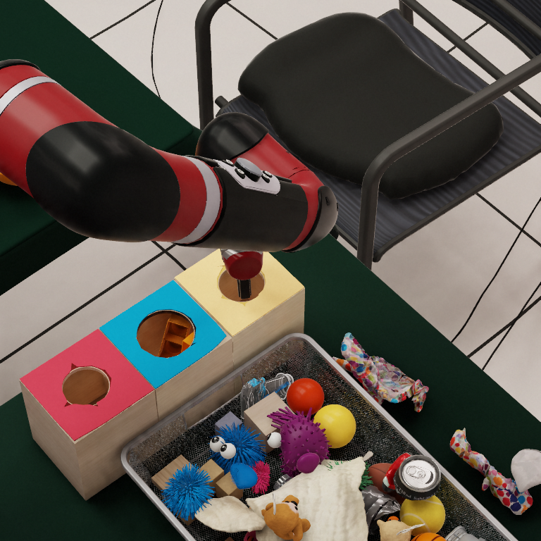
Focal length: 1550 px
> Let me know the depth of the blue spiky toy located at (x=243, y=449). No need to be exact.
2.1 metres
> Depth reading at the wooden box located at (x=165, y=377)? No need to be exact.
2.0 metres
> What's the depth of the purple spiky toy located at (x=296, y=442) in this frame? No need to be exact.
2.1 metres
